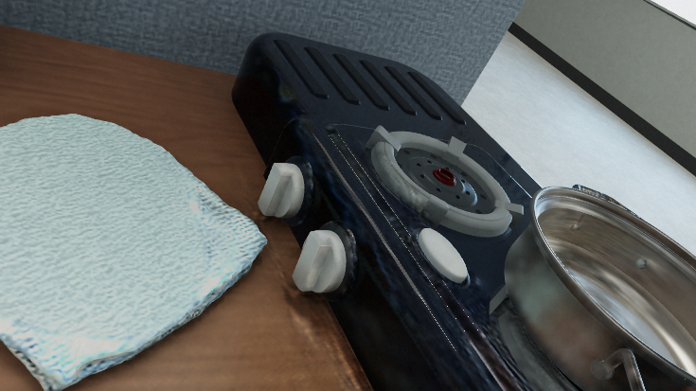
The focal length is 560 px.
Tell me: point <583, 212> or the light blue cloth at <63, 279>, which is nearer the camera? the light blue cloth at <63, 279>
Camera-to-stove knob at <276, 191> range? about 10.6 in
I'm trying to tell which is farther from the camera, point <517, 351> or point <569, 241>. point <569, 241>
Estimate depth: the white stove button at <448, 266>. about 8.9 in
